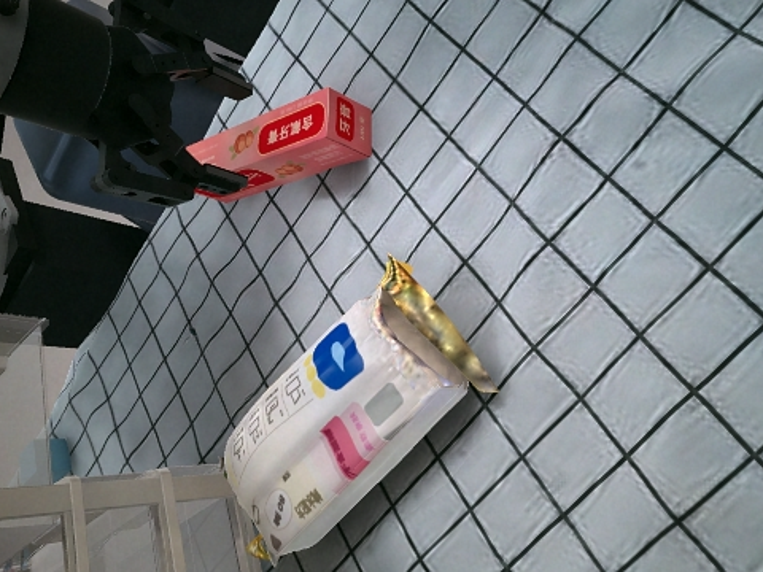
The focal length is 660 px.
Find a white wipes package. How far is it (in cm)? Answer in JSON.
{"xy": [388, 345], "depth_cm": 37.7}
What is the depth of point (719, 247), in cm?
32.5
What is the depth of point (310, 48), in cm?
55.6
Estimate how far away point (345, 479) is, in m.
0.393
